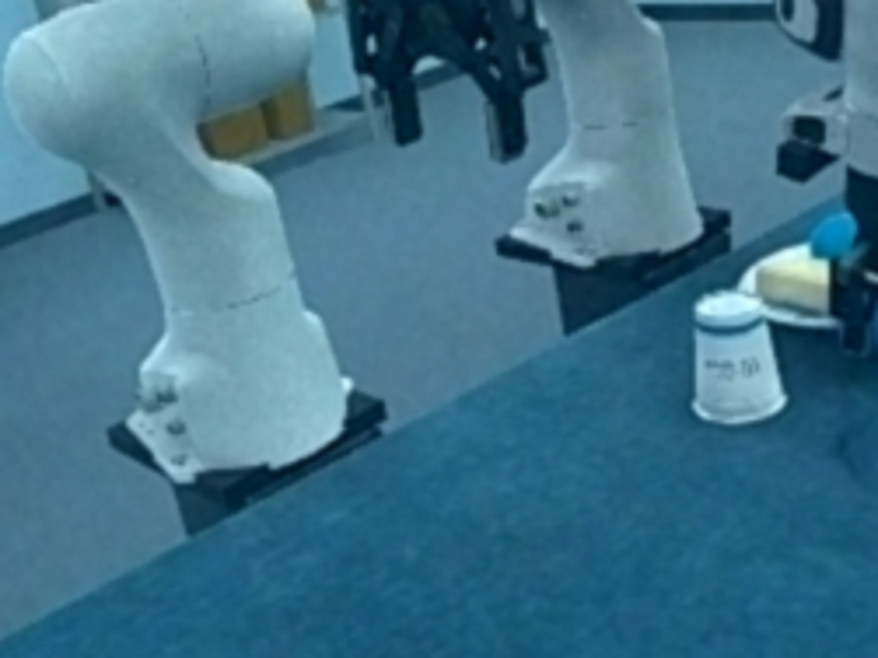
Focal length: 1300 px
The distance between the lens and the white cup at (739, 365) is 1013 millimetres.
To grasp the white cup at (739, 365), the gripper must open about 59 millimetres.
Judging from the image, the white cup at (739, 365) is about 105 millimetres long.
